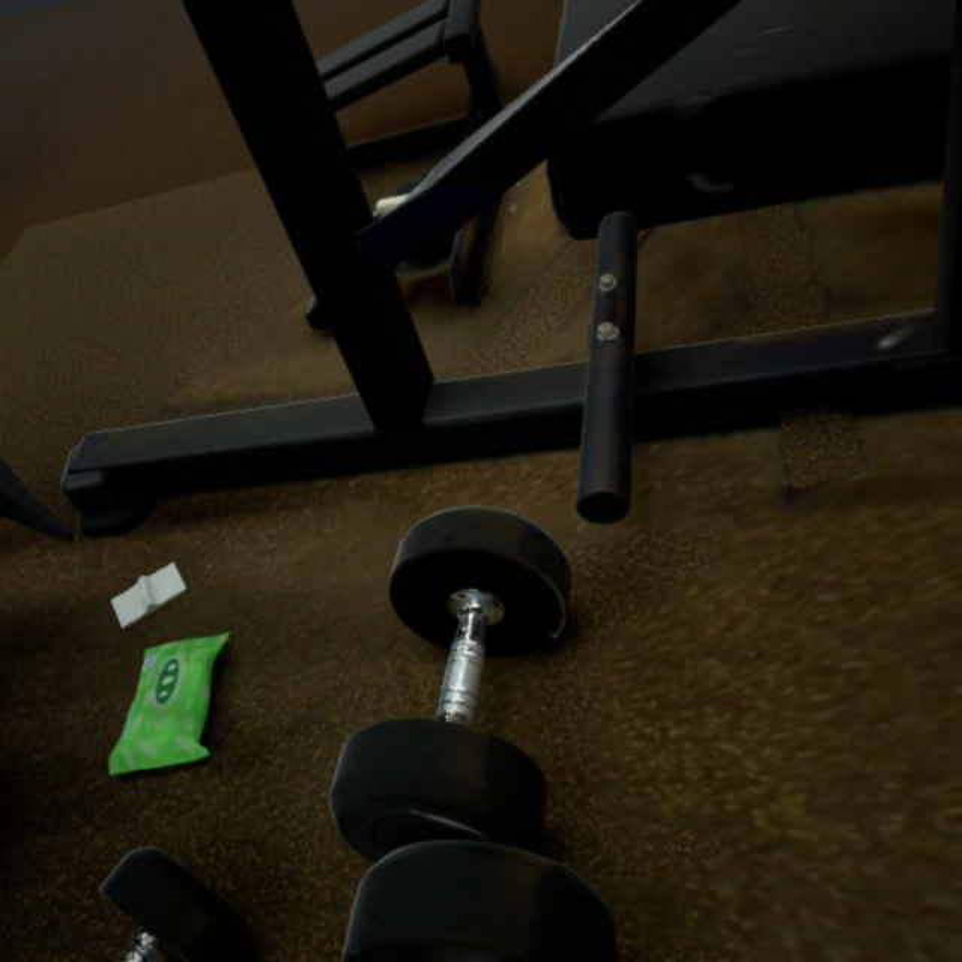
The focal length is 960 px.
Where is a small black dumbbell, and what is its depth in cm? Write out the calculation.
Pixel: (151, 875)
Opposite edges: (113, 904), (229, 904)
Size in the image = 229 − 113 = 116 px
Real size ≈ 7.9 cm
Depth = focal length × real size / size in the image = 960 × 7.9 / 116 = 65.4 cm
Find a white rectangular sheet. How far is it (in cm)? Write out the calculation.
Pixel: (172, 583)
Opposite edges: (115, 613), (179, 574)
Size in the image = √((179 − 115)² + (613 − 574)²) = 75 px
Real size ≈ 7.7 cm
Depth = focal length × real size / size in the image = 960 × 7.7 / 75 = 98.6 cm
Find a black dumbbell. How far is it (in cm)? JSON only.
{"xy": [487, 785], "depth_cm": 62.7}
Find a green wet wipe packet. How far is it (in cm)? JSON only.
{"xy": [170, 710], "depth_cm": 87.6}
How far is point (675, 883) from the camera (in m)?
0.677
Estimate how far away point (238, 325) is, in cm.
140.4
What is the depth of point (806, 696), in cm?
74.9
